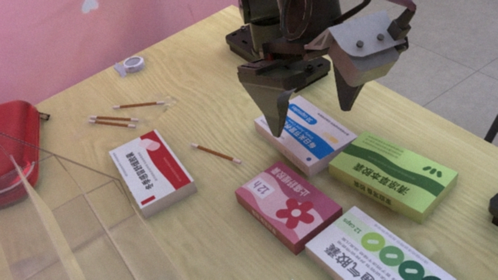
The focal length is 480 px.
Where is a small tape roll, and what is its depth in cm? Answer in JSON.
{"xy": [133, 68], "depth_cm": 82.0}
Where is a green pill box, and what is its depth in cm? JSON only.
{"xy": [373, 161], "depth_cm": 55.3}
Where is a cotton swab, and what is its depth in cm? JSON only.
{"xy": [190, 143], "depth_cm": 65.8}
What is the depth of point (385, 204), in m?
0.527
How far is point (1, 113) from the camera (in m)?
0.716
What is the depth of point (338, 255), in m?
0.473
